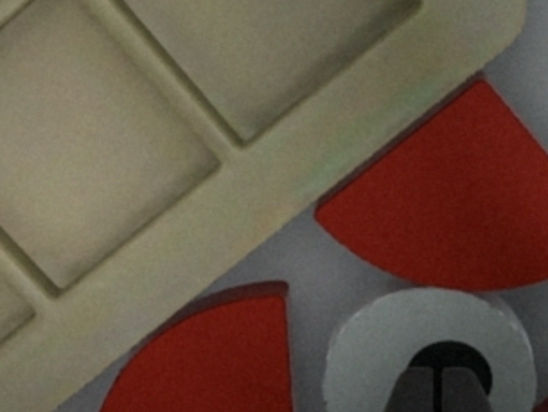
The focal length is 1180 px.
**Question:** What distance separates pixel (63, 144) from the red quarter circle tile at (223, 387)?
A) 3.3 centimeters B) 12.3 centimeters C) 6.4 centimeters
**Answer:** A

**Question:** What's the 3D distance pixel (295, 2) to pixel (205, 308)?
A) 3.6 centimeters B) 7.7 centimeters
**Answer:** A

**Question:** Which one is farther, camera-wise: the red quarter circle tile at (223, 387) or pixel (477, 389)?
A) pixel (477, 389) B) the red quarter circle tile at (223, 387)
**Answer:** B

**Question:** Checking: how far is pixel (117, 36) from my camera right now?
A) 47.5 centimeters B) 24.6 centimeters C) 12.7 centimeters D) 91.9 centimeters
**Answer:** C

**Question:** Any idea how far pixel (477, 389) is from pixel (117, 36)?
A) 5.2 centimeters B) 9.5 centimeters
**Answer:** A

